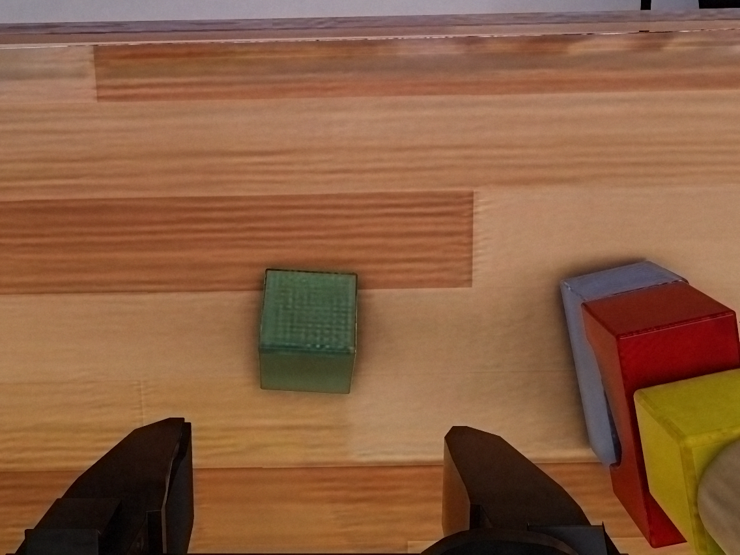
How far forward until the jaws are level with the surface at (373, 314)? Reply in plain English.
9.1 cm in the pointing direction.
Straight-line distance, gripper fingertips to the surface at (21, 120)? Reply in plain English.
approx 14.6 cm
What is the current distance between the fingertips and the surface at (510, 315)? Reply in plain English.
I'd put it at 10.9 cm.
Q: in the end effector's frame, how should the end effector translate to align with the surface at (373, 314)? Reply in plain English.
Go 1.7 cm right and 0.8 cm up.
